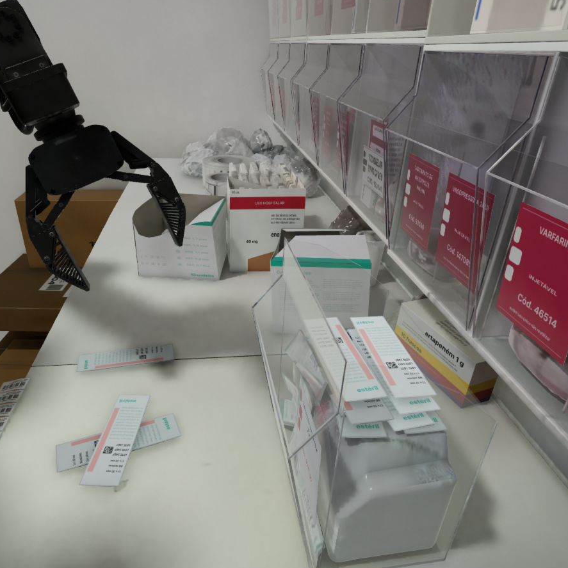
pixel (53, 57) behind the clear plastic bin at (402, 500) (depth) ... 1.138 m
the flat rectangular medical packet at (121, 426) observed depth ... 0.473 m
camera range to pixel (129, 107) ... 1.577 m
